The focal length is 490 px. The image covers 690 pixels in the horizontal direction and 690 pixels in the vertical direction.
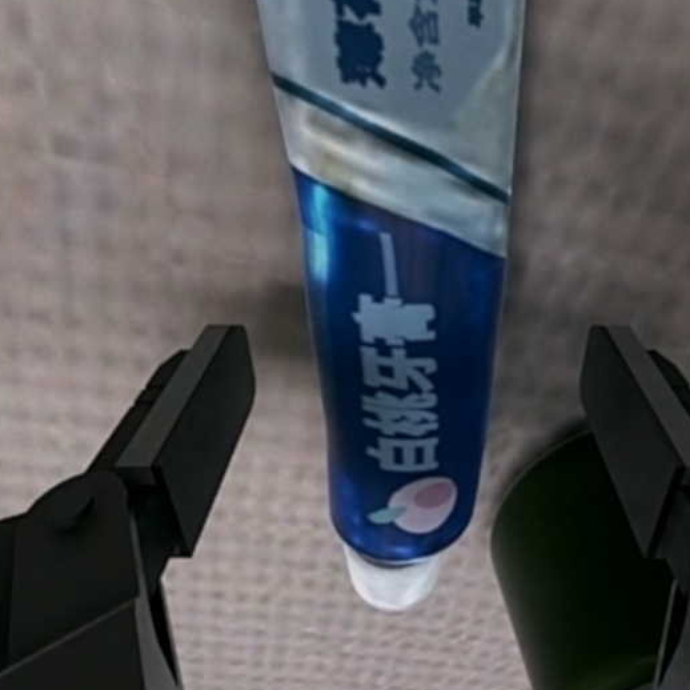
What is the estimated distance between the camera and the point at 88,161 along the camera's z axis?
111mm

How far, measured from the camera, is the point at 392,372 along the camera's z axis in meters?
0.100

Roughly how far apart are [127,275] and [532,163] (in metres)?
0.101

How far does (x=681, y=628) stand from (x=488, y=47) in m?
0.093

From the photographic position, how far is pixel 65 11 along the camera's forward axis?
0.300 ft

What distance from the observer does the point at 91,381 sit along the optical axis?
0.153 m

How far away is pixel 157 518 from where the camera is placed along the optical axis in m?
0.086

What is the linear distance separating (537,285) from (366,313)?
0.050 m

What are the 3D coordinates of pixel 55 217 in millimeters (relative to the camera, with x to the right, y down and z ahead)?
(-65, -33, 121)

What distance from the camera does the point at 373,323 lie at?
0.314 feet

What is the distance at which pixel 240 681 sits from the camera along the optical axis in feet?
0.837

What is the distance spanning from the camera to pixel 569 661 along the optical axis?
123 millimetres

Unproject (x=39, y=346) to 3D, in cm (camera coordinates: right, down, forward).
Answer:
(-7.7, -0.4, 14.7)

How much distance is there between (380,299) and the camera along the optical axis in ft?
0.304

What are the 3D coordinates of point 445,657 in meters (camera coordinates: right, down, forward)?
(0.046, 0.120, 0.232)

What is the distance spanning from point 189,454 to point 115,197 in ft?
0.206

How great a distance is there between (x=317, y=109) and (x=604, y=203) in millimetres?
68
